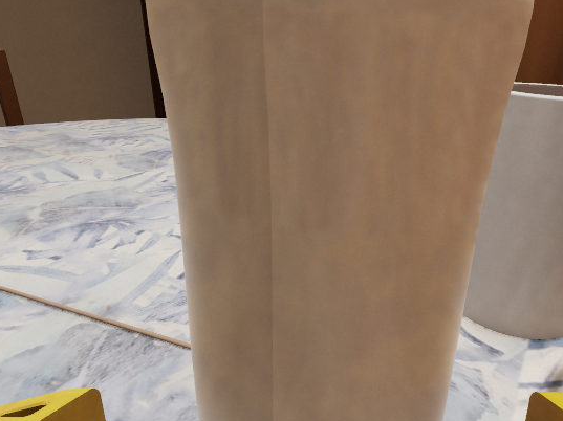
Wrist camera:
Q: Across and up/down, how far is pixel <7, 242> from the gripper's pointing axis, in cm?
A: Left 27.1 cm, then down 6.2 cm
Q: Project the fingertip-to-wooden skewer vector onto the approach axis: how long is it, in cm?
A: About 14.6 cm
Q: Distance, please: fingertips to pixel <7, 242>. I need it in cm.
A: About 36.4 cm
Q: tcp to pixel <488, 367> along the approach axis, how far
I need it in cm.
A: About 11.5 cm
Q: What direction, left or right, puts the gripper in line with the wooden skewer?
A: Left
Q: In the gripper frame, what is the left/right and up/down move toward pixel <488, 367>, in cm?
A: Right 9.6 cm, then down 8.8 cm
